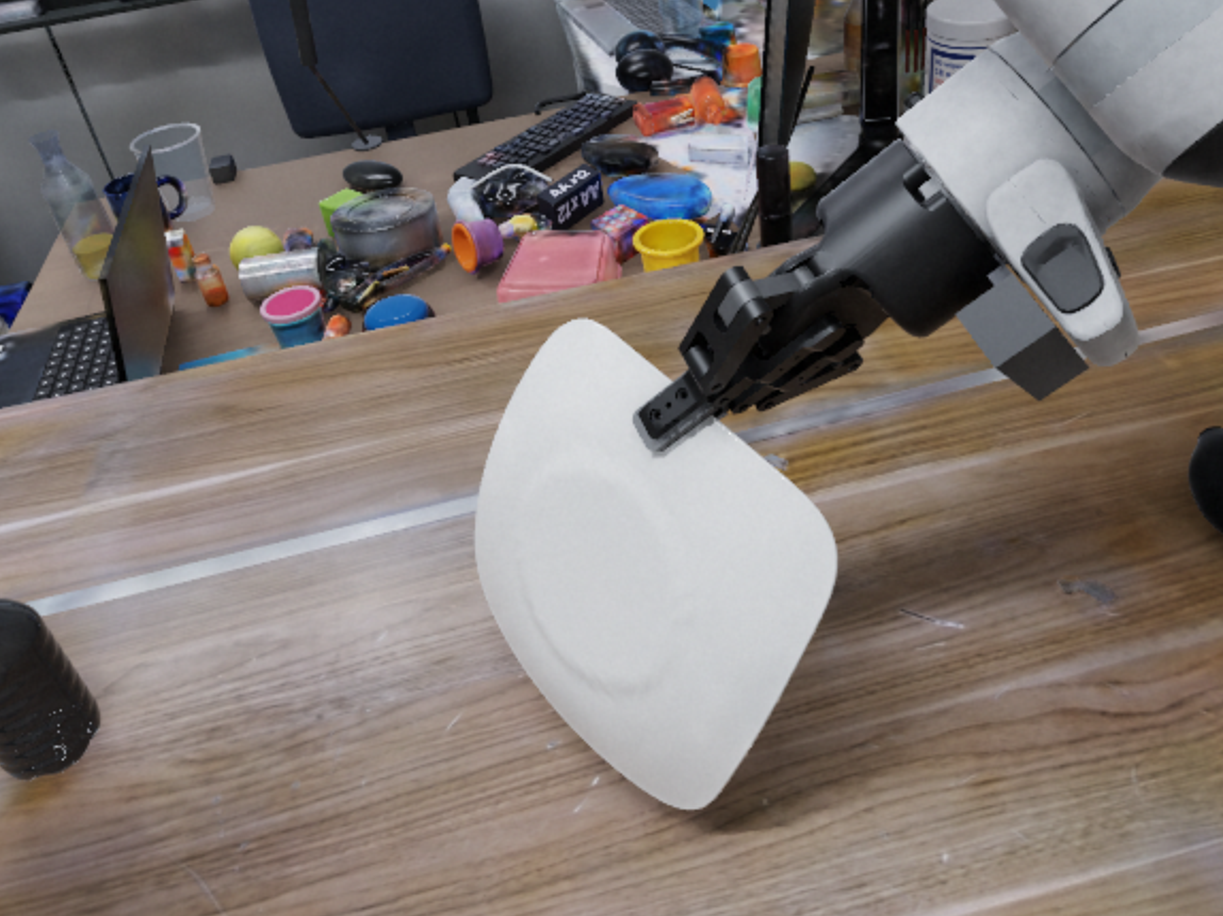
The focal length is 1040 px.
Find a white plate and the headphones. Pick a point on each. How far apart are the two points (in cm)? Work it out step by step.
White plate: pixel (721, 616), depth: about 47.0 cm
Headphones: pixel (636, 58), depth: about 175.9 cm
Offset in the image plane: about 56.8 cm
Depth offset = 175.9 - 47.0 = 128.9 cm
Distance = sqrt(offset in the image plane^2 + depth offset^2) = sqrt(56.8^2 + 128.9^2) = 140.9 cm
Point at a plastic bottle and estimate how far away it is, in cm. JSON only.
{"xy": [11, 640], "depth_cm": 57.7}
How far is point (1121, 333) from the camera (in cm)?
38.0
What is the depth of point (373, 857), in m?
0.558
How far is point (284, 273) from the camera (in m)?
1.305
